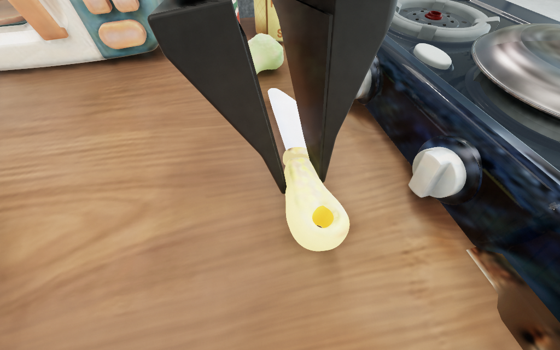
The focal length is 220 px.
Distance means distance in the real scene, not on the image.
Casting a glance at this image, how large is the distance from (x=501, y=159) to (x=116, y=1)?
0.272 meters

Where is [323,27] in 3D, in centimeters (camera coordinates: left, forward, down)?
(-1.3, 6.4, -4.3)

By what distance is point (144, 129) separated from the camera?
0.160m

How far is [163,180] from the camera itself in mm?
134

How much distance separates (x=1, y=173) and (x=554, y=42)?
0.316 meters

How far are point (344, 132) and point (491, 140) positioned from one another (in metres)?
0.080

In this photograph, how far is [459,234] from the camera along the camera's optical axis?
0.115m

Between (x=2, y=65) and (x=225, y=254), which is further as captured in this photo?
(x=2, y=65)

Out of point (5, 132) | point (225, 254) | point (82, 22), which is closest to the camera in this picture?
point (225, 254)

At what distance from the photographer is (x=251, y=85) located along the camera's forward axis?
0.066 metres

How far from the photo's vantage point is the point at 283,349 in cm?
8.7

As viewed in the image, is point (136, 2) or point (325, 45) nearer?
point (325, 45)

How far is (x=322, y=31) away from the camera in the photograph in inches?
2.56

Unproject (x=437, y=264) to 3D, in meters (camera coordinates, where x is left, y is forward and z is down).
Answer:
(-0.077, 0.106, 0.044)

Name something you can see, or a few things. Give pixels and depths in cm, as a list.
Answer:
- yellow handled toy knife [325, 213]: 9.6 cm
- stove knob [450, 174]: 10.7 cm
- white stove button [432, 55]: 13.9 cm

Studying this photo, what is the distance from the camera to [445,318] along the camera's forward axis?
0.305 feet

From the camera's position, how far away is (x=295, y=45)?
9.3cm

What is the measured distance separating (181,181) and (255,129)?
0.260ft
